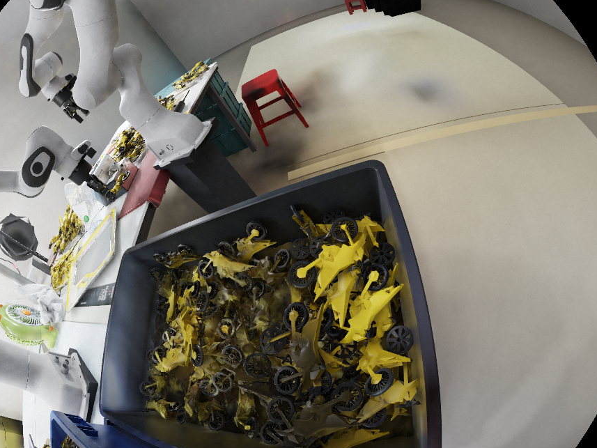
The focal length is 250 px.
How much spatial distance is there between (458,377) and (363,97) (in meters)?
1.893

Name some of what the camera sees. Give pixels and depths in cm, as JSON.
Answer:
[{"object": "motorcycle", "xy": [265, 271], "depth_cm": 44.1}]

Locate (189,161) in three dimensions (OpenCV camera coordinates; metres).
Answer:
(-0.303, -0.180, 0.637)

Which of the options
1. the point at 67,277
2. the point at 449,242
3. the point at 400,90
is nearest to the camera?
the point at 67,277

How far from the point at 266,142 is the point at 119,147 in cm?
112.5

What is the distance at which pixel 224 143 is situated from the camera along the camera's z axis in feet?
6.187

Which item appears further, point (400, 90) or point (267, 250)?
point (400, 90)

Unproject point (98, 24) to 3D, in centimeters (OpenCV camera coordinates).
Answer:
(-43.0, -46.3, 29.5)

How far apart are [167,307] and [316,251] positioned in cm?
41.9

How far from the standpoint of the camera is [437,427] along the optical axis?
0.155m

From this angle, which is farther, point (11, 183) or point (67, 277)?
point (67, 277)

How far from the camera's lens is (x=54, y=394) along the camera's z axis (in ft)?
0.852

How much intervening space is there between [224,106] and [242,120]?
45.0cm

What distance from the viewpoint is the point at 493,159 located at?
1064 mm

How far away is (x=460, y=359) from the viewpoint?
704 mm

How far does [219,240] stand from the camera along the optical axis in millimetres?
489

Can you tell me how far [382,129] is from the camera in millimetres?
1482

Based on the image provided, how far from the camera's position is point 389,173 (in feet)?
4.212
